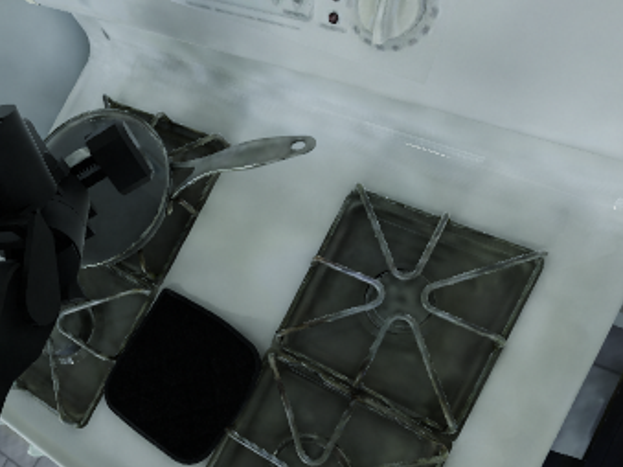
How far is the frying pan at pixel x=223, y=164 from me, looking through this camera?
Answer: 45.7 cm.
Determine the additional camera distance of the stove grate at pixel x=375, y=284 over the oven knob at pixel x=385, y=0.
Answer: Looks like 12.3 cm.
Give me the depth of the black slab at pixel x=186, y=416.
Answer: 45.7 cm or so.
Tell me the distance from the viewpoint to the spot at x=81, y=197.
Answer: Looks like 36.1 cm.
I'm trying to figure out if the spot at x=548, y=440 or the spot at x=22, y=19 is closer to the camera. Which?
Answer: The spot at x=548, y=440 is closer to the camera.
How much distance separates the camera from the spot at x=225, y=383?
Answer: I'd estimate 46.6 cm.
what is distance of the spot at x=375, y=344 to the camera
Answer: Estimated at 45.0 cm.
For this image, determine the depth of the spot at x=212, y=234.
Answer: Roughly 54.7 cm from the viewpoint.
